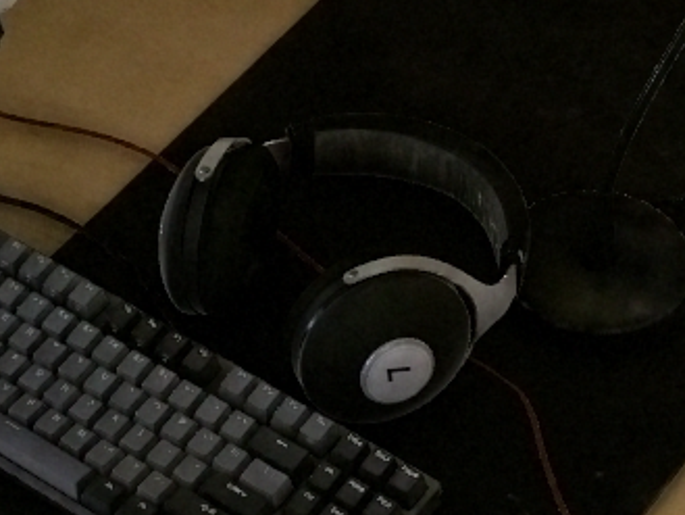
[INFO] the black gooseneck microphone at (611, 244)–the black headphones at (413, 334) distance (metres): 0.16
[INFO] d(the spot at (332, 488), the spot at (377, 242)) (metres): 0.22
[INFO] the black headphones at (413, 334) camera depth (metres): 1.52
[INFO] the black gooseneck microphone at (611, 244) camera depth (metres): 1.61
